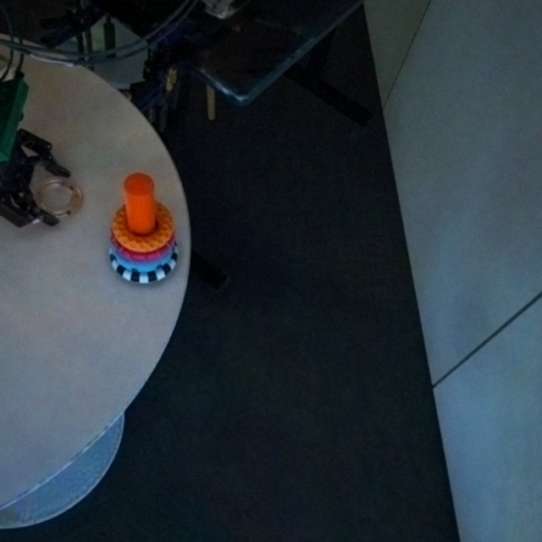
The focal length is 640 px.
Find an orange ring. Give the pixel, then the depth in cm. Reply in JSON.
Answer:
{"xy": [119, 227], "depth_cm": 92.4}

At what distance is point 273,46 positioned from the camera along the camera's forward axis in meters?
1.27

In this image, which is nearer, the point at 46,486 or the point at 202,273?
the point at 46,486

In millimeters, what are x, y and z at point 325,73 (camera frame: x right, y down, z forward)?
(212, -769, 2472)

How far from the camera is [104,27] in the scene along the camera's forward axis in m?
1.37

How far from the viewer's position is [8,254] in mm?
989

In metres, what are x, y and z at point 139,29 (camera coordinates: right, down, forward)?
(-0.255, -0.468, 1.231)

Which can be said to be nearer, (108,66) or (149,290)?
(149,290)

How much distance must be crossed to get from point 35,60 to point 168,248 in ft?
1.68

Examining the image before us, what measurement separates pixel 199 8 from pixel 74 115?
0.34 m

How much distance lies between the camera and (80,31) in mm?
1330

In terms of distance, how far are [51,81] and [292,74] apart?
1.52 metres

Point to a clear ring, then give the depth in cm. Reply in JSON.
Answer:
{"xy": [66, 184], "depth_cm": 104.0}

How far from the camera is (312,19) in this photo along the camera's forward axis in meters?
1.32

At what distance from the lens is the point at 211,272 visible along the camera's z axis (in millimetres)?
2054

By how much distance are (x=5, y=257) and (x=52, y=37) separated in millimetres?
536

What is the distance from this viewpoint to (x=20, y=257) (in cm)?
99.0

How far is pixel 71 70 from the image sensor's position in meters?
1.18

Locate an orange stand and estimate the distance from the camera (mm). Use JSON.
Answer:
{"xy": [141, 194], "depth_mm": 846}

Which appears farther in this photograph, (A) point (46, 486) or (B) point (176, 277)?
(A) point (46, 486)
